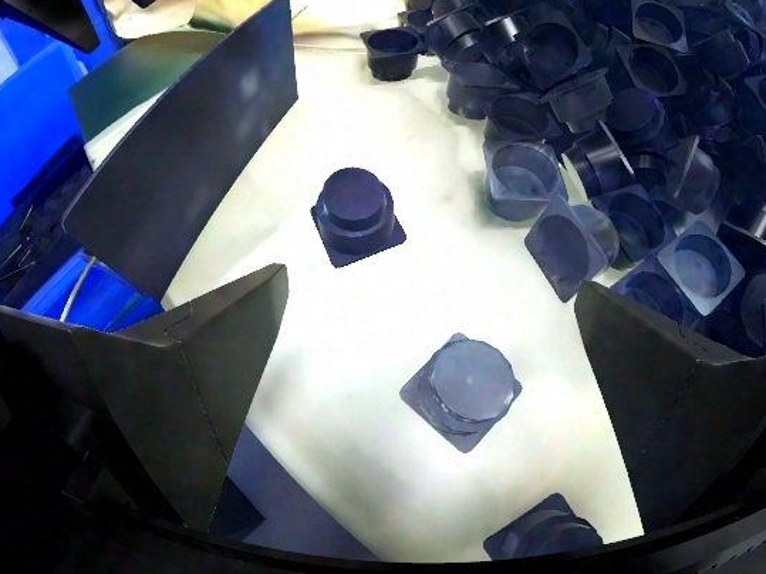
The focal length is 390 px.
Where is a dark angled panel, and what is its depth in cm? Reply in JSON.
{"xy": [135, 247], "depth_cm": 15.3}
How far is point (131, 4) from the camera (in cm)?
33.8
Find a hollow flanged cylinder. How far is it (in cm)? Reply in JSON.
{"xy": [576, 259], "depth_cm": 20.1}
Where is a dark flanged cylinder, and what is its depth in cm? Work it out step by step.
Location: (347, 222)
Edge pixels: (337, 170), (371, 255)
Size in the image = sqrt((371 - 337)^2 + (255 - 170)^2) = 92 px
Actual size: about 4.7 cm
Distance from the camera = focal length * actual size / size in the image = 390 * 4.7 / 92 = 19.9 cm
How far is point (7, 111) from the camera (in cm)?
40.4
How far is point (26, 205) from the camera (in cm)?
45.8
